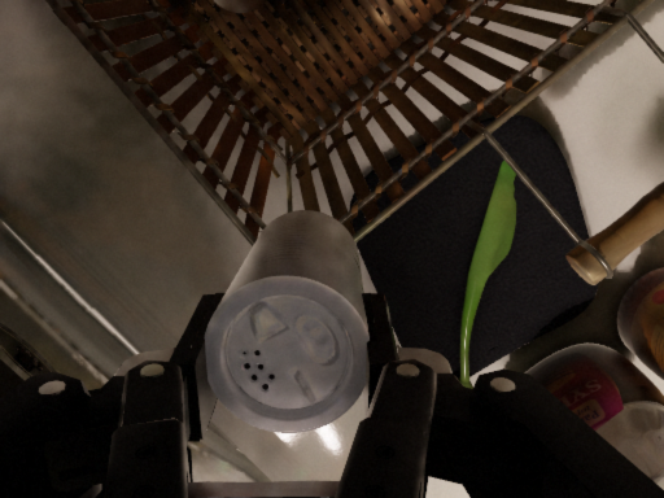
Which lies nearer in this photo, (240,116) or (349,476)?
(349,476)

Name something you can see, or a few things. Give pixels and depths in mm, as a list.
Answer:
- salt shaker (289,361): 145 mm
- green utensil (492,253): 363 mm
- basket (590,258): 262 mm

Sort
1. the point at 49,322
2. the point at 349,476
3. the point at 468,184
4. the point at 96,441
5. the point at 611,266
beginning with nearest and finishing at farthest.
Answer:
1. the point at 349,476
2. the point at 96,441
3. the point at 611,266
4. the point at 468,184
5. the point at 49,322

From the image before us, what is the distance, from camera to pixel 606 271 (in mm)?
262

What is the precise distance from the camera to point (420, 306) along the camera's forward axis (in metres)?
0.38

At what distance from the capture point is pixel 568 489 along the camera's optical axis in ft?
0.32

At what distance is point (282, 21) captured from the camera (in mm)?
341

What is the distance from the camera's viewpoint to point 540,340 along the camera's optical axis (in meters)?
0.40

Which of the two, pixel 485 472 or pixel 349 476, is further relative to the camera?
pixel 485 472

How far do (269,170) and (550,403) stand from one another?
241mm

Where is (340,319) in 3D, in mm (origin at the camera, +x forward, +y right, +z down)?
(140, 2, 17)

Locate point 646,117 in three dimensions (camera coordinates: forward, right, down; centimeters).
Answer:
(36.5, 19.4, -8.1)

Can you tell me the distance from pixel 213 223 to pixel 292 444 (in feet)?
0.54

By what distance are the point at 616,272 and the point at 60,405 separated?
0.36m

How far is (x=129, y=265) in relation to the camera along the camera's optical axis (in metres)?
0.38

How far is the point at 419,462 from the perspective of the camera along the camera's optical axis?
0.10 metres

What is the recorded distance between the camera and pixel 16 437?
0.11 m

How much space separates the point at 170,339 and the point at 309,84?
0.614 ft
